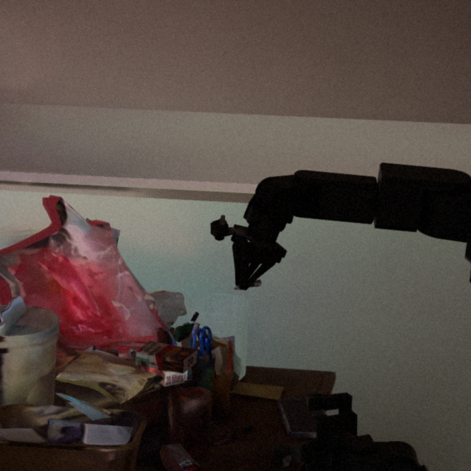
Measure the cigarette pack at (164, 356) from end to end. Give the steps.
True span ≈ 10.5 cm
Edge pixels: (136, 351), (196, 362)
Span in the image = √((196 − 136)² + (362 − 351)²) = 61 px
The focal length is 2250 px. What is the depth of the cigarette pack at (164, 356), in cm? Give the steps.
Distance = focal length × true span ÷ span in the image = 2250 × 10.5 ÷ 61 = 387.3 cm
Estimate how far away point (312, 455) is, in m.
3.387
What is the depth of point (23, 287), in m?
3.962
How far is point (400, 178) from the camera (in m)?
4.020
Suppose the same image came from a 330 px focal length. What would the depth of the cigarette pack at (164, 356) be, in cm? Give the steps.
Distance = focal length × true span ÷ span in the image = 330 × 10.5 ÷ 61 = 56.8 cm
